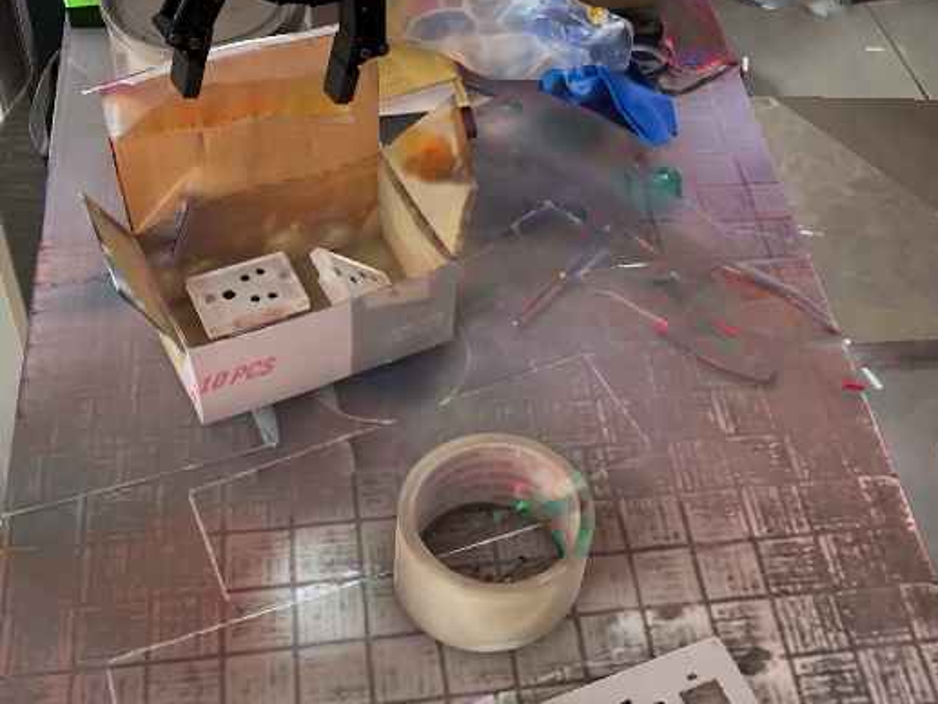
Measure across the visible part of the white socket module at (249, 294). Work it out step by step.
Actual size ≈ 5.8 cm
Edges: (198, 310), (299, 279)
Size in the image = sqrt((299 - 198)^2 + (310 - 279)^2) = 106 px
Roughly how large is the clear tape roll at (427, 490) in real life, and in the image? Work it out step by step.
Actual size ≈ 10.4 cm
Edges: (487, 651), (501, 432)
Size in the image = sqrt((501 - 487)^2 + (651 - 432)^2) = 219 px
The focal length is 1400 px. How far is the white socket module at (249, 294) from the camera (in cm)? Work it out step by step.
Depth = focal length * actual size / size in the image = 1400 * 5.8 / 106 = 76.6 cm
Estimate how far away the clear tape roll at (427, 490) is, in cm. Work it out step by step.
Depth = focal length * actual size / size in the image = 1400 * 10.4 / 219 = 66.5 cm
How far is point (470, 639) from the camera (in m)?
0.658
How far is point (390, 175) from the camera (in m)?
0.796
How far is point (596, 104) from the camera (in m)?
0.873
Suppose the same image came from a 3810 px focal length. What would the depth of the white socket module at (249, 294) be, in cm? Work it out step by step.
Depth = focal length * actual size / size in the image = 3810 * 5.8 / 106 = 208.5 cm
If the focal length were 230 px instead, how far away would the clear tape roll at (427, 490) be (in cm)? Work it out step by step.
Depth = focal length * actual size / size in the image = 230 * 10.4 / 219 = 10.9 cm
